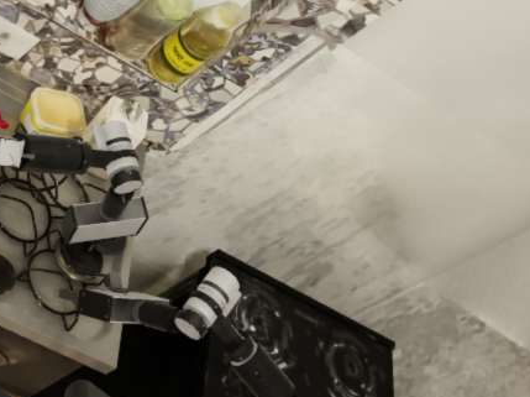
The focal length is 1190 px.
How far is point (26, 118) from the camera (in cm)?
237.4
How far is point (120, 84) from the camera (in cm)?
241.8
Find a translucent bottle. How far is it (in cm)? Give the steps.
Location: (135, 24)
Opposite edges: (137, 6), (164, 36)
Span in pixels = √((164 - 137)² + (36 - 6)²) = 40 px
Actual span ≈ 7.8 cm
Distance = focal length · actual span / span in pixels = 1190 · 7.8 / 40 = 232.1 cm
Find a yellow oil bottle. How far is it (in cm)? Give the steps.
Location: (197, 36)
Opposite edges: (180, 27), (207, 60)
Span in pixels = √((207 - 180)² + (60 - 27)²) = 43 px
Actual span ≈ 8.3 cm
Distance = focal length · actual span / span in pixels = 1190 · 8.3 / 43 = 229.7 cm
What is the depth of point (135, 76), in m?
2.39
